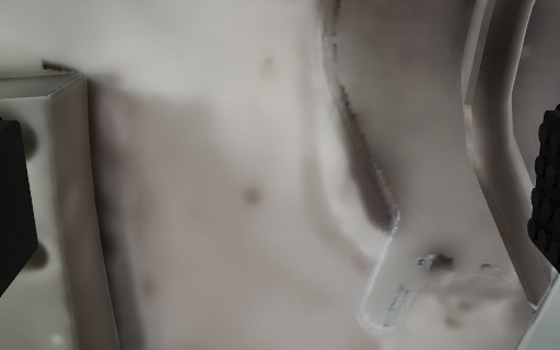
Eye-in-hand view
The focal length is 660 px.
**Say the depth of the surface at (557, 191).**
Around 9.0 centimeters

**Quick one: depth of the surface at (30, 333)?**
Around 24.1 centimeters

**The surface at (517, 114) or the surface at (89, 164): which one is nearer the camera?**
The surface at (517, 114)

**Give the 3D distance separating the surface at (517, 114) and the surface at (30, 333).**
Around 18.8 centimeters

**Please tell me whether the surface at (534, 61) or the surface at (93, 265) is farther from the camera.**
The surface at (93, 265)

**Please report the distance between the lens and the surface at (78, 113).**
Around 25.0 centimeters

**In the actual world, the surface at (89, 164) is how far from the surface at (534, 61)?**
Around 17.2 centimeters

